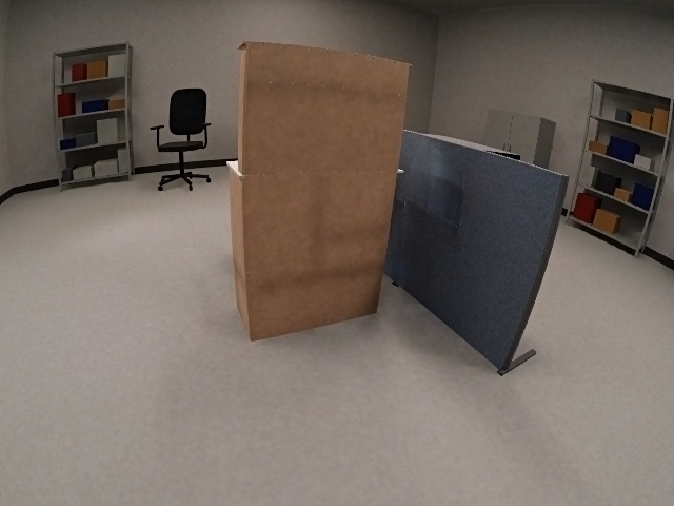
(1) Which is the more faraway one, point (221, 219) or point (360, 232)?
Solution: Point (221, 219)
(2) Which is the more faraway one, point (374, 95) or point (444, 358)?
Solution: Point (444, 358)
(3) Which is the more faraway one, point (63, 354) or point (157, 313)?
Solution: Point (157, 313)
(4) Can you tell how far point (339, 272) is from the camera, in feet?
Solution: 4.5 feet
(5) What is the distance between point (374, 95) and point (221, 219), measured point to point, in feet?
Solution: 6.0 feet
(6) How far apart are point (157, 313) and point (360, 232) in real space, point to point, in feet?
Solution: 3.3 feet
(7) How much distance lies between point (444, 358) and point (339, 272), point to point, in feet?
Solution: 1.9 feet
